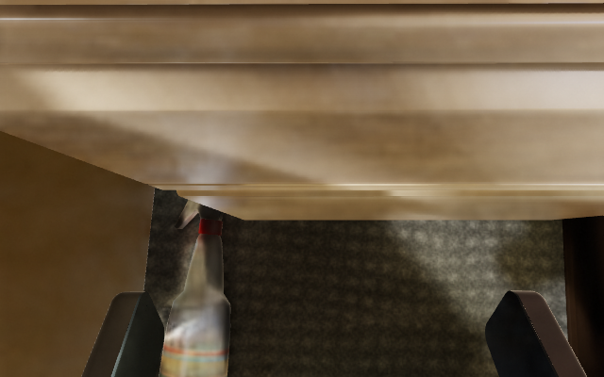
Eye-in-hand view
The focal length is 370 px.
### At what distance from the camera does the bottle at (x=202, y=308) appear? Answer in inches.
In camera coordinates, the bottle at (x=202, y=308) has a depth of 19.2 in.

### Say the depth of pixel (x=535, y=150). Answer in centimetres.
The distance between the lens and pixel (x=535, y=150) is 11.1 cm.

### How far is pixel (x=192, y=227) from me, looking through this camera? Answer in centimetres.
Pixel (x=192, y=227) appears at a camera distance of 55.6 cm.

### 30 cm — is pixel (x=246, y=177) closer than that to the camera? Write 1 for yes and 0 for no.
1

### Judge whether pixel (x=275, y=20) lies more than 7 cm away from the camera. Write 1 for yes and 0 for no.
0

